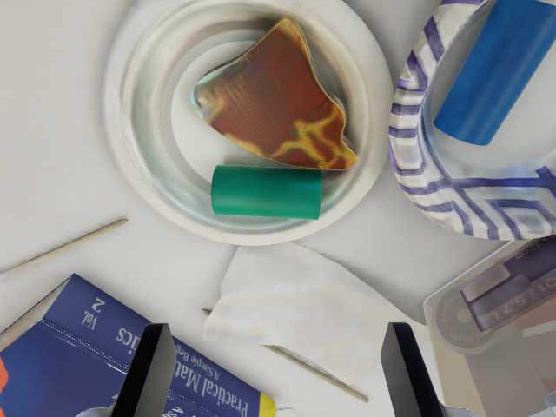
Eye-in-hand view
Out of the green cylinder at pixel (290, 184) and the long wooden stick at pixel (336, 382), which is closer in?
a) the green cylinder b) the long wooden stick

a) the green cylinder

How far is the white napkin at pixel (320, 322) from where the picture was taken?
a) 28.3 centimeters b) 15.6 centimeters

a) 28.3 centimeters

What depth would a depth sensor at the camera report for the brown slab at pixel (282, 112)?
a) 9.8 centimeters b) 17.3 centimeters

b) 17.3 centimeters

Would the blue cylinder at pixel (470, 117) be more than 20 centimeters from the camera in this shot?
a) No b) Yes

a) No

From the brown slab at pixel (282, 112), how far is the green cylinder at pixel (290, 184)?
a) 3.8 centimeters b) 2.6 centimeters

a) 3.8 centimeters

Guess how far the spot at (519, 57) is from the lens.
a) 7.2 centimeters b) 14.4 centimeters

b) 14.4 centimeters

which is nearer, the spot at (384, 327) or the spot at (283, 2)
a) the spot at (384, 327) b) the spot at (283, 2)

b) the spot at (283, 2)

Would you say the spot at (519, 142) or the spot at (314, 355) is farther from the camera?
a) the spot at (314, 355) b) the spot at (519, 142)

a) the spot at (314, 355)

